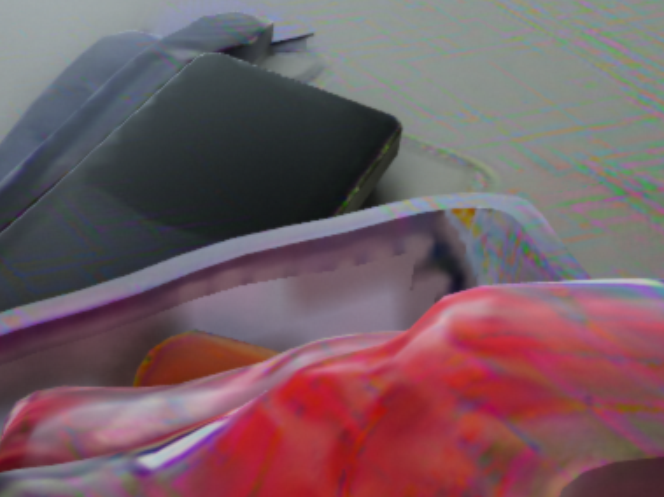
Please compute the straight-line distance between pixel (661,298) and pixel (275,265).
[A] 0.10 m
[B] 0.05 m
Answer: [A] 0.10 m
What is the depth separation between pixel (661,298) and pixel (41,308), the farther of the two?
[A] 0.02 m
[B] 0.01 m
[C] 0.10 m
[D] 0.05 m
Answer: [D] 0.05 m
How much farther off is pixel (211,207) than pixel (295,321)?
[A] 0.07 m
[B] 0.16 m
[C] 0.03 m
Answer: [A] 0.07 m
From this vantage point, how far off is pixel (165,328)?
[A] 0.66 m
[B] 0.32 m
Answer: [B] 0.32 m
